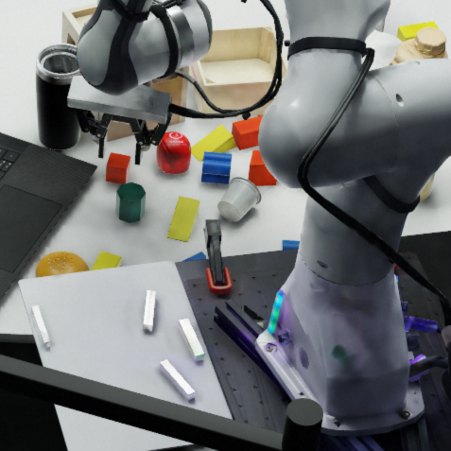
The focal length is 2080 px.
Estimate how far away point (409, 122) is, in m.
2.190
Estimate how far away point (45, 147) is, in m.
2.970
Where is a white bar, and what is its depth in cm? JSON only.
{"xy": [148, 296], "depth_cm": 252.4}
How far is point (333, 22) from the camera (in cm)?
218.0
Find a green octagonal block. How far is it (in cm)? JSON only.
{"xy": [130, 203], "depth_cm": 283.6}
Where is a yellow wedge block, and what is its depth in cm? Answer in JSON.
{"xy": [186, 215], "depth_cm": 285.2}
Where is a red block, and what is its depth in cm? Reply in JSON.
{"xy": [120, 165], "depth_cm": 290.3}
